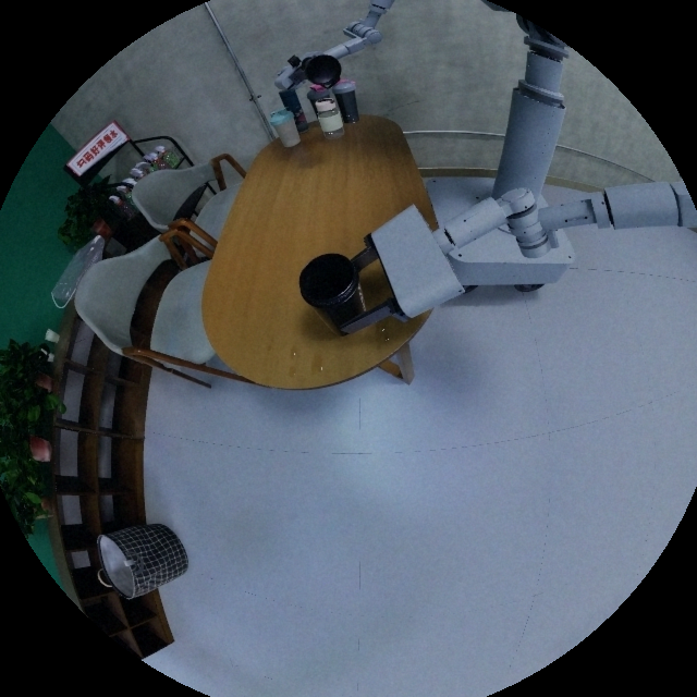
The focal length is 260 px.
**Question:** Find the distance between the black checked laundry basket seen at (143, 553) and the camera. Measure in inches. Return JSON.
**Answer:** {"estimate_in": 27}

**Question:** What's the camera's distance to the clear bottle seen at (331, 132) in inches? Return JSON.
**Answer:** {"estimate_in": 28}

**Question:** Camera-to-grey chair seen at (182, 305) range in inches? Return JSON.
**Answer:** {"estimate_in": 32}

